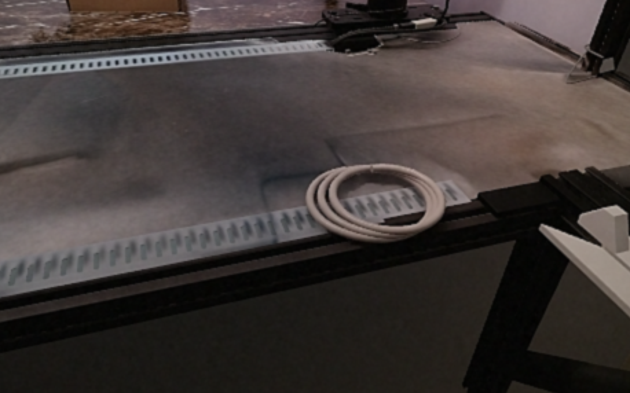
(1) When you look at this photo, can you tell me which of the two, the point at x=286, y=278 or the point at x=248, y=84, is positioned farther away from the camera that took it?
Solution: The point at x=248, y=84.
(2) What's the camera's distance to the point at x=599, y=26? A rough figure will do.
Solution: Approximately 65 centimetres.
(3) Find the distance between the point at x=396, y=48 and the camera. A rough figure will do.
Solution: Approximately 73 centimetres.
(4) How much extra depth does the point at x=491, y=139 have over the point at x=143, y=315? A rough figure will do.
Solution: Approximately 18 centimetres.
